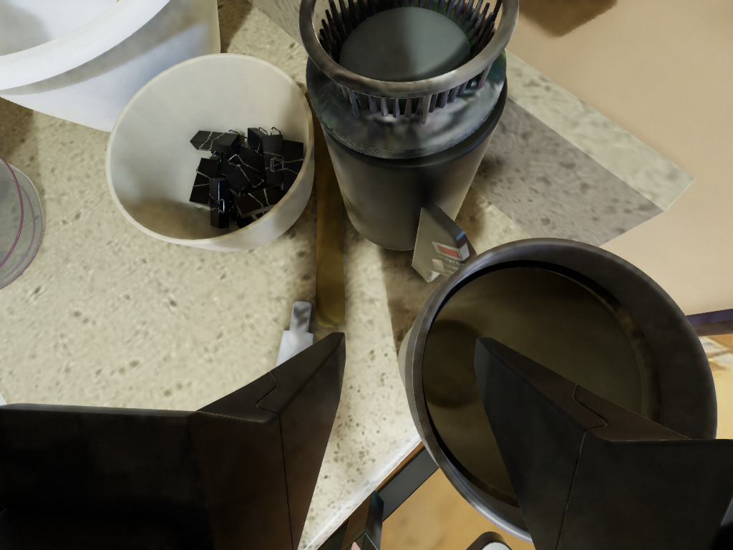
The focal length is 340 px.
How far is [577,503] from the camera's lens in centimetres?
5.7

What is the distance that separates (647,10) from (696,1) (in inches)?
0.68

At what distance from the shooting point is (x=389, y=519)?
3.424 feet

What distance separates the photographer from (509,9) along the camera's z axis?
0.14 metres

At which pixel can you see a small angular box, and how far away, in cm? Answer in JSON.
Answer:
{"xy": [439, 245], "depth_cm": 20.1}

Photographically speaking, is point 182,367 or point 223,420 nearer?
point 223,420

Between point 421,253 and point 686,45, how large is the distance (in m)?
0.16

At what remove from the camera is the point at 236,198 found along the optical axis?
0.927 ft

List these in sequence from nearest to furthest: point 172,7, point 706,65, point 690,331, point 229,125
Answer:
point 690,331 → point 706,65 → point 172,7 → point 229,125

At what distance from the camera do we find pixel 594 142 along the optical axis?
0.20 m

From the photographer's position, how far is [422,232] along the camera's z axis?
0.21m

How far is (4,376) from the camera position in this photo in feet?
0.98

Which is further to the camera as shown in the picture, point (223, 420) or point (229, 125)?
point (229, 125)

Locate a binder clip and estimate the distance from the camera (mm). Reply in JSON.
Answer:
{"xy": [244, 171], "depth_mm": 301}

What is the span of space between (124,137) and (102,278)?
0.442 feet

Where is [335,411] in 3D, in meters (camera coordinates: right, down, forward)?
(-0.009, 0.039, 0.095)

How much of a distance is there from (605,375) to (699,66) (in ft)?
0.48

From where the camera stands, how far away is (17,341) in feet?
1.00

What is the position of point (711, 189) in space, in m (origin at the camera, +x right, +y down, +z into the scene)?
(0.188, -0.046, 0.183)
